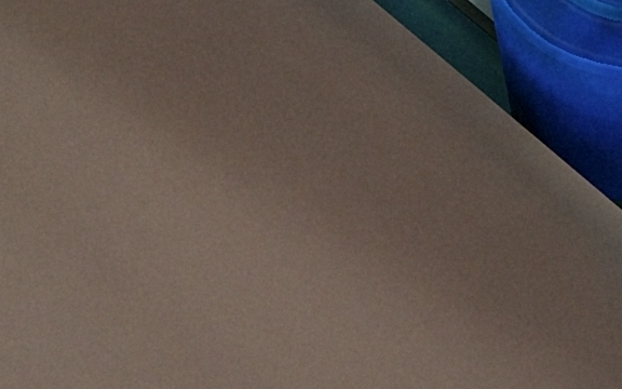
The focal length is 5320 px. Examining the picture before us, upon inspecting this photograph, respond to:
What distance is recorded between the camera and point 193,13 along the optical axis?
0.59 metres

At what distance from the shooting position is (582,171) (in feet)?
1.95

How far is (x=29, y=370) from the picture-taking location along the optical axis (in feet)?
1.87

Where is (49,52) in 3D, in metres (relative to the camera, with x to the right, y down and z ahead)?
(-0.029, -0.016, 0.587)

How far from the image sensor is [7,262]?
57.5 cm

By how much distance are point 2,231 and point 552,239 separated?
6.0 centimetres

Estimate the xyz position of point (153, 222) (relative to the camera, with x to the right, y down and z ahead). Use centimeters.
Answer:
(-1.7, 0.3, 57.6)

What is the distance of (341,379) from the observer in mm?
565

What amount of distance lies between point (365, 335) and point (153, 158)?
3.2 centimetres

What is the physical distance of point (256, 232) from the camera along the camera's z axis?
22.60 inches

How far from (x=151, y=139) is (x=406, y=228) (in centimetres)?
3.0

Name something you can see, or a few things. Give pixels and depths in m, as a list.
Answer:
- blue cylinder [595, 44]: 0.573 m

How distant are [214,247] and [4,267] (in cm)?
2.3

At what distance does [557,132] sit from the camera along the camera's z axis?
590 mm

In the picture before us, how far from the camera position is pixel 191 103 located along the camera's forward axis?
0.58 metres
